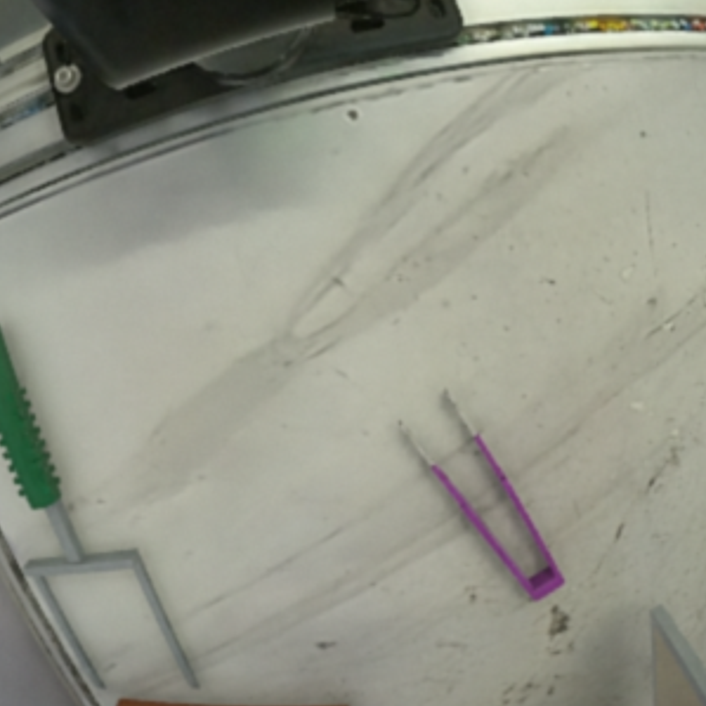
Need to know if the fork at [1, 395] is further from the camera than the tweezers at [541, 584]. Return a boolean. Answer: False
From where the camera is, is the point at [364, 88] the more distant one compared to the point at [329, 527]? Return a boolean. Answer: False
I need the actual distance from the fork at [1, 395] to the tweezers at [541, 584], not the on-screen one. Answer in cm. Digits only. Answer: 32.2
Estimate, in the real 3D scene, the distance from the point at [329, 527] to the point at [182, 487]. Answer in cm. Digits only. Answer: 8.4
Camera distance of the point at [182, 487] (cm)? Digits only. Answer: 28.0
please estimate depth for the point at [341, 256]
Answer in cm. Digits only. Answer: 25.5
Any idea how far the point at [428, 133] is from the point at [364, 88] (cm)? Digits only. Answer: 3.6
